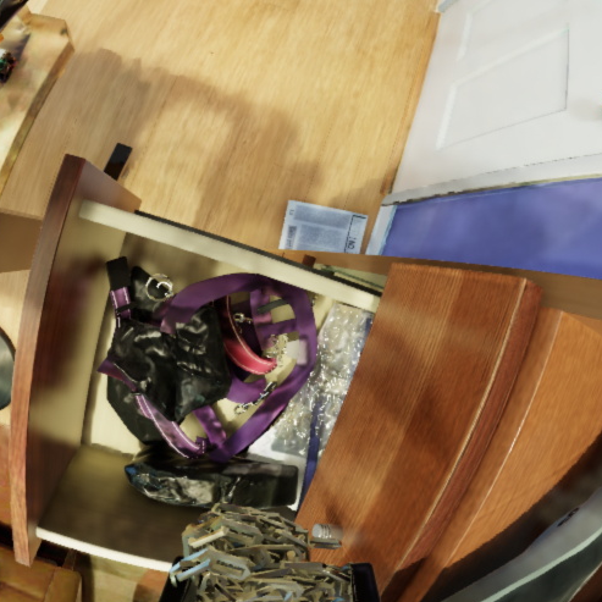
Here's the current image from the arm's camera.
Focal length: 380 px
> How far off is the metal chain at (233, 585) from whoever took this picture? [mm]
82 mm.
> whether the purple straps at (187, 443) is farther from the viewer than pixel (376, 71)
True or false?
False.
> Depth reading at pixel (4, 111)? [mm]
345 mm.
> Tell me the distance between the purple straps at (187, 443) and the wooden drawer at (385, 492). [mm]
265 mm.
